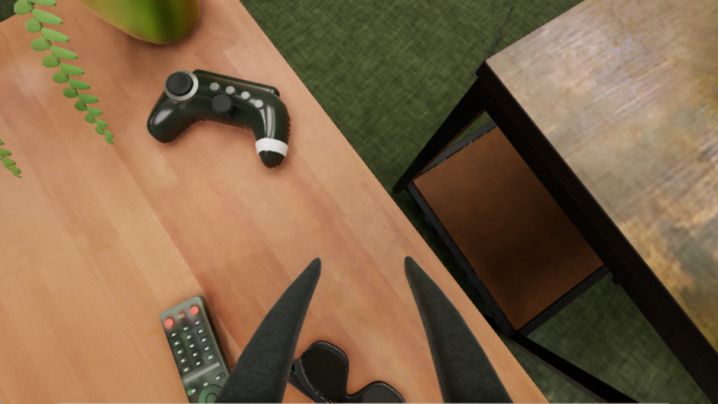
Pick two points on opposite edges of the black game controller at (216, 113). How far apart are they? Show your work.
Physical span ≈ 14.6 cm
Opposite edges: (157, 100), (289, 131)
Apparent span = √((289 − 157)² + (131 − 100)²) = 136 px
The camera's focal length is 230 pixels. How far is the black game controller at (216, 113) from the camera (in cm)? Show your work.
Distance from the camera = focal length × physical span ÷ apparent span = 230 × 14.6 ÷ 136 = 24.7 cm
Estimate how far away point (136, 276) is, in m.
0.259
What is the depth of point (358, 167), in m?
0.283
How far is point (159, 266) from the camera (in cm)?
26.1
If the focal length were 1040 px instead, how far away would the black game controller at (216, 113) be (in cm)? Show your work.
Distance from the camera = focal length × physical span ÷ apparent span = 1040 × 14.6 ÷ 136 = 111.6 cm
